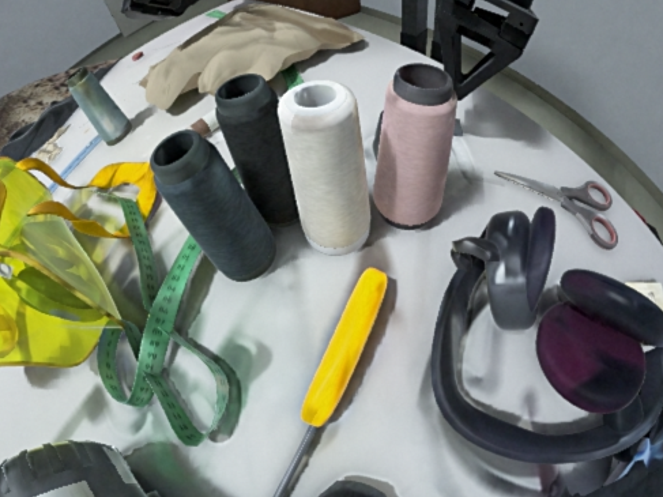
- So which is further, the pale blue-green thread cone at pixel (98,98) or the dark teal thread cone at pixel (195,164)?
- I'd go with the pale blue-green thread cone.
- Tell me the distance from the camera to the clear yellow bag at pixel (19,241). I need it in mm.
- Depth: 126 millimeters.
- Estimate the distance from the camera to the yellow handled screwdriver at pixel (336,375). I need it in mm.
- Roughly 167 millimeters from the viewpoint.
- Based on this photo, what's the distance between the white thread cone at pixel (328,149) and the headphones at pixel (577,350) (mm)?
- Just about 189 millimeters.
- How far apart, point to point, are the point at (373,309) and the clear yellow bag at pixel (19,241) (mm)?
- Roughly 236 millimeters in a straight line.
